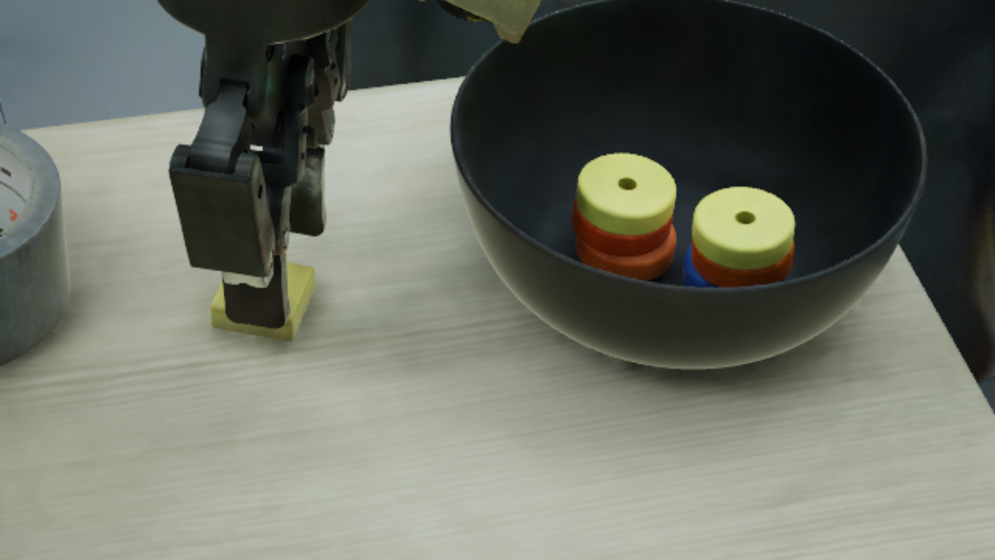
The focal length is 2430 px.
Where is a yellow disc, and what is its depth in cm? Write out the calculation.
Position in the image: (628, 192)
Endpoints: (575, 195), (676, 195)
Apparent size = 676 - 575 = 101 px
True size ~ 3.7 cm
Distance = focal length * true size / apparent size = 2430 * 3.7 / 101 = 89.0 cm
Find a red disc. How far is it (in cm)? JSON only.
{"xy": [644, 241], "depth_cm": 89.1}
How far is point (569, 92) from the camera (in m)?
0.938
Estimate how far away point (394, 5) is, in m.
1.212
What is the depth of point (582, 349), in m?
0.880
